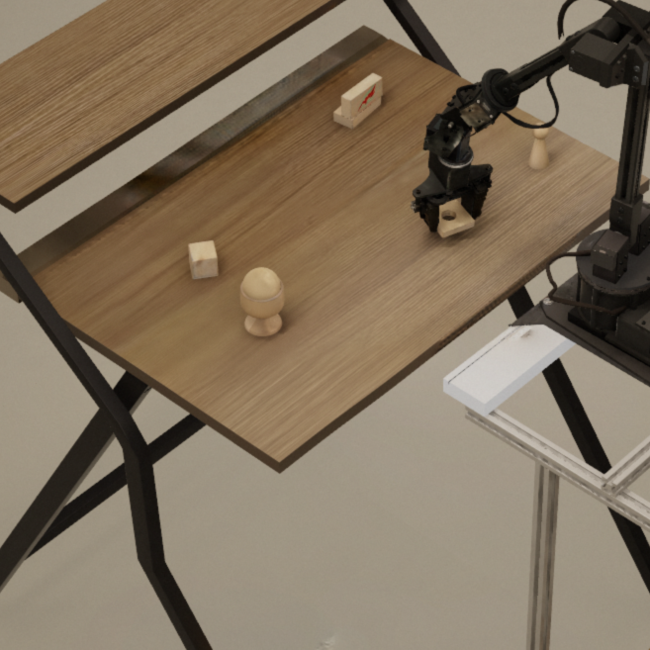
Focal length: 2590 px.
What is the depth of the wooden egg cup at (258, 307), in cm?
285.6
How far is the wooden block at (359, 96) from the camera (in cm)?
325.0
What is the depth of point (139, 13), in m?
3.099
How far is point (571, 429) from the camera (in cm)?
345.6
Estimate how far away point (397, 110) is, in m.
3.180
